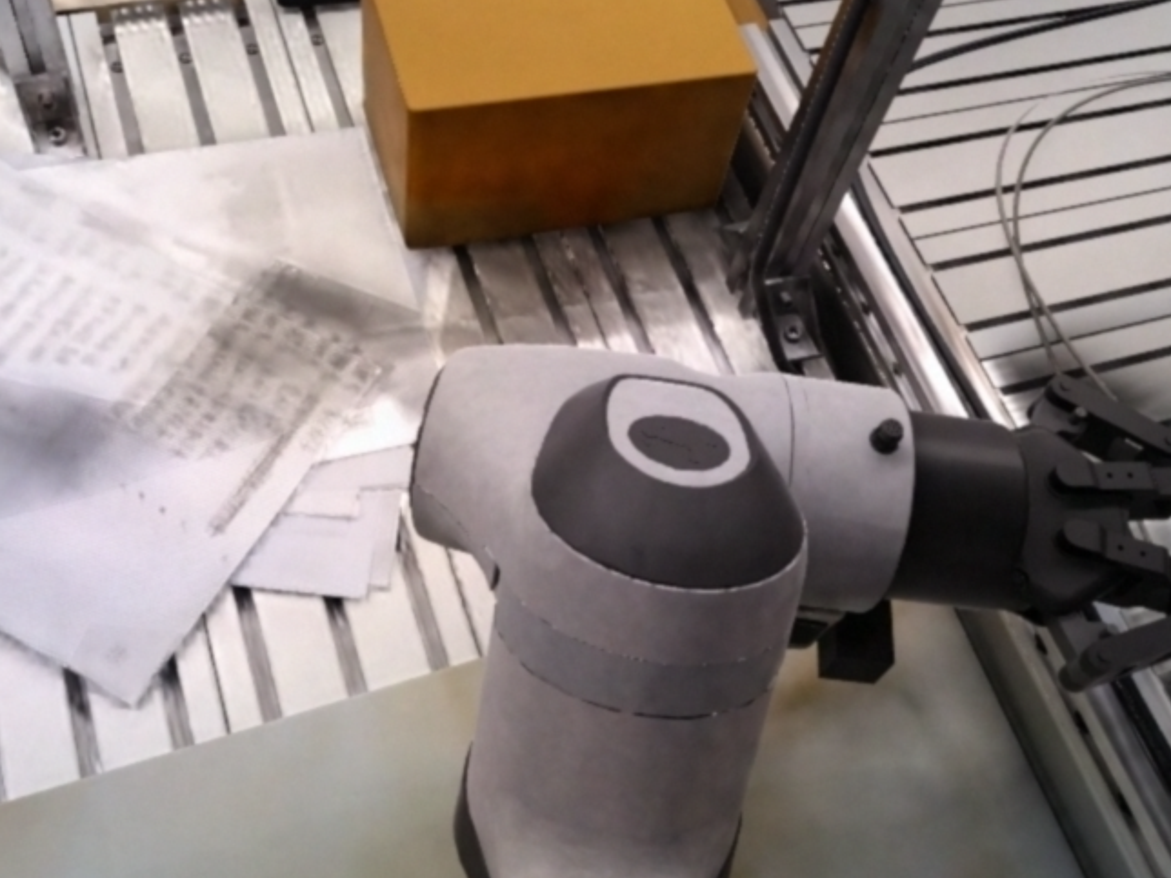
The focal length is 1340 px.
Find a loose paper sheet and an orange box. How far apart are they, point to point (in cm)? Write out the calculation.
Loose paper sheet: at (391, 504), depth ≈ 67.2 cm
Orange box: at (510, 51), depth ≈ 68.7 cm
Gap in the image plane ≈ 23.9 cm
Depth gap = 68.7 − 67.2 = 1.5 cm
Total distance = √(gap in the image plane² + depth gap²) = √(23.9² + 1.5²) = 23.9 cm
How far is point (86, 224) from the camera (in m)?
0.709
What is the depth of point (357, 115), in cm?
79.7
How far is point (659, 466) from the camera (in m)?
0.397
